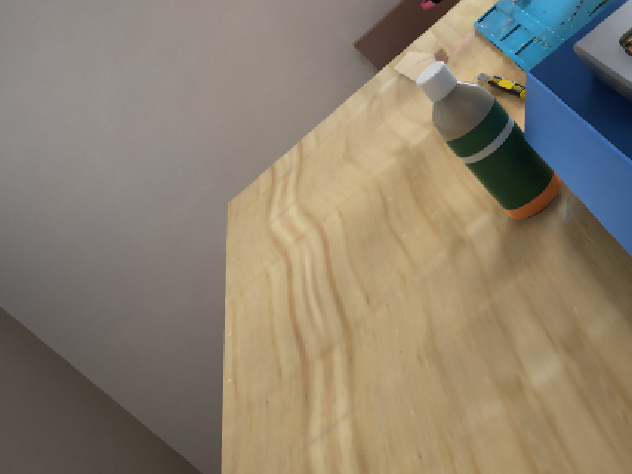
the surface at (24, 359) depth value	62.3 inches
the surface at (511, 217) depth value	28.4 inches
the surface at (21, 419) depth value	57.6 inches
